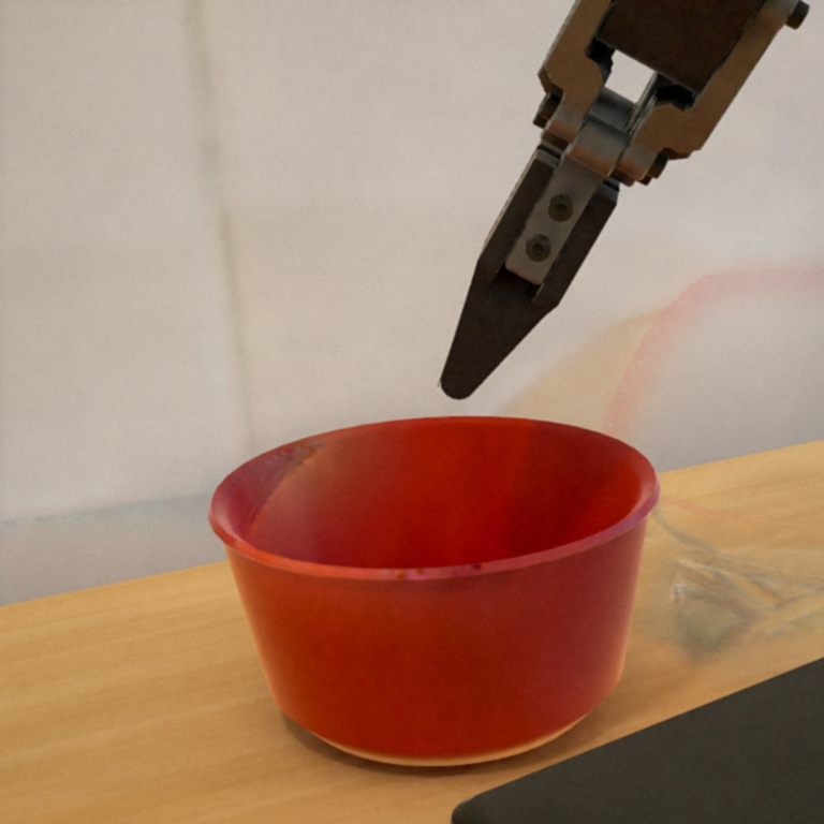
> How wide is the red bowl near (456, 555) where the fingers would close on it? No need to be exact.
approximately 9 cm
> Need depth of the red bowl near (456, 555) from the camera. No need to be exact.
approximately 49 cm
